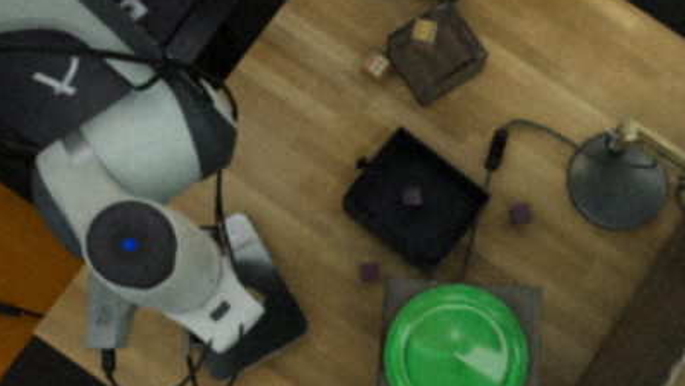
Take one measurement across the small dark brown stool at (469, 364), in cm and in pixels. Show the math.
Actual span ≈ 19.7 cm
Endpoints: (378, 358), (538, 369)
Apparent span = √((538 - 378)² + (369 - 358)²) = 160 px
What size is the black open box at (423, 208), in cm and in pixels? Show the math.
Actual span ≈ 18.5 cm
Endpoints: (358, 158), (461, 237)
Apparent span = √((461 - 358)² + (237 - 158)²) = 130 px
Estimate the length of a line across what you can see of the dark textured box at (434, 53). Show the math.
Actual span ≈ 12.2 cm
Endpoints: (401, 76), (471, 29)
Apparent span = √((471 - 401)² + (76 - 29)²) = 84 px
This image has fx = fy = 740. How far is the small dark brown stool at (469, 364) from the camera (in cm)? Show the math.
Depth = focal length · actual span / apparent span = 740 · 19.7 / 160 = 91.1 cm
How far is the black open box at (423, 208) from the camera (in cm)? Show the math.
Depth = focal length · actual span / apparent span = 740 · 18.5 / 130 = 105.3 cm
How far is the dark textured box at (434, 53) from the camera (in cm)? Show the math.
Depth = focal length · actual span / apparent span = 740 · 12.2 / 84 = 107.5 cm
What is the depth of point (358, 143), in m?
1.096
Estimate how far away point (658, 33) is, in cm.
113.9
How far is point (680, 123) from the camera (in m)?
1.121
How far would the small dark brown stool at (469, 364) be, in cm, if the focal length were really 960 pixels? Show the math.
Depth = focal length · actual span / apparent span = 960 · 19.7 / 160 = 118.2 cm
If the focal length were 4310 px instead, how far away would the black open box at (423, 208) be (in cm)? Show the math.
Depth = focal length · actual span / apparent span = 4310 · 18.5 / 130 = 613.3 cm
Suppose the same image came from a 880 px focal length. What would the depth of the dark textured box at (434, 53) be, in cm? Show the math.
Depth = focal length · actual span / apparent span = 880 · 12.2 / 84 = 127.8 cm
